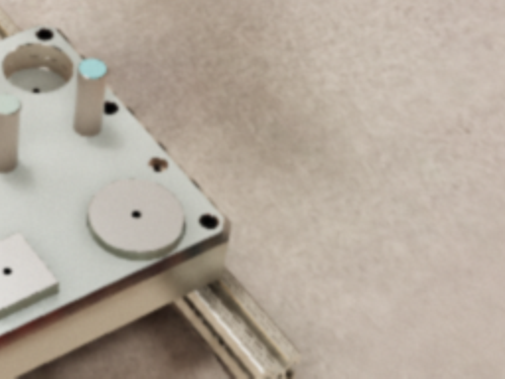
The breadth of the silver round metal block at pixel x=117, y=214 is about 5.1 centimetres.
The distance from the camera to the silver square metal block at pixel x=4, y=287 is 84.1 centimetres.
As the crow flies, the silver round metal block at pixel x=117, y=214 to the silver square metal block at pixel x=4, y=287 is 7.7 centimetres.
